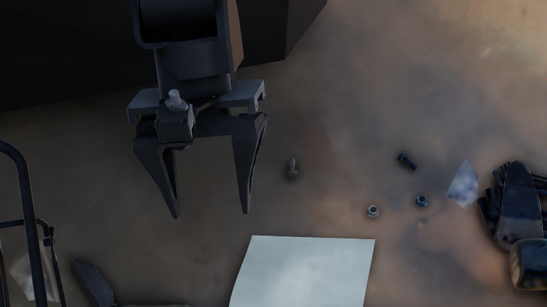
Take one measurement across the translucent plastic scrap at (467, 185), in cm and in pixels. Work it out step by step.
Real size ≈ 3.0 cm
Opposite edges: (454, 177), (477, 192)
Size in pixels = √((477 − 454)² + (192 − 177)²) = 27 px
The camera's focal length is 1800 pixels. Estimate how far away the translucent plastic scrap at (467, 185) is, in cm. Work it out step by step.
Depth = focal length × real size ÷ size in pixels = 1800 × 3.0 ÷ 27 = 200.0 cm
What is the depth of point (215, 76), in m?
1.408
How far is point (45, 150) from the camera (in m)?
1.908
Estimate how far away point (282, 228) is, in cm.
186.0
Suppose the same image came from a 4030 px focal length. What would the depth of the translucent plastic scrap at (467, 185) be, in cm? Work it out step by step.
Depth = focal length × real size ÷ size in pixels = 4030 × 3.0 ÷ 27 = 447.8 cm
